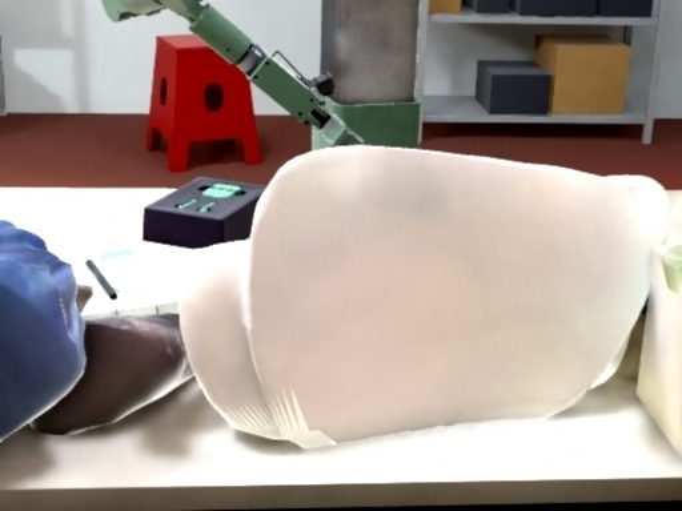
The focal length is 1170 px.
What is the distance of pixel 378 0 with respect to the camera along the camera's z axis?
5.837 ft

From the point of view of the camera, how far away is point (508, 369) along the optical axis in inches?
44.49

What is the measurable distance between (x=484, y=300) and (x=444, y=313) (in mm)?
43

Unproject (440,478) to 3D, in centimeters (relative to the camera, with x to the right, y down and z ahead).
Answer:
(8.7, 19.6, 103.0)

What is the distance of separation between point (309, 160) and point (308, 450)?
10.51 inches

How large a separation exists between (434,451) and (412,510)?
0.065m

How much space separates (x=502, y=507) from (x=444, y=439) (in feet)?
0.282

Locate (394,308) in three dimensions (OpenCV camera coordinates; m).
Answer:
(0.049, 0.048, 1.067)

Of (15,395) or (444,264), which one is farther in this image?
(444,264)

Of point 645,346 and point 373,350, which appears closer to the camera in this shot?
point 373,350

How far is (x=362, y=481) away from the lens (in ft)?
3.352

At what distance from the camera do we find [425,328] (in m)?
1.086

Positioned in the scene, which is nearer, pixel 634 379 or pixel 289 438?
pixel 289 438

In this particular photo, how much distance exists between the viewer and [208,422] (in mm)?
1112

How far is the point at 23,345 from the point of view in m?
0.964

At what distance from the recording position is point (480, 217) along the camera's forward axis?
1084 mm

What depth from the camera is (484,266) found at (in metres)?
1.095
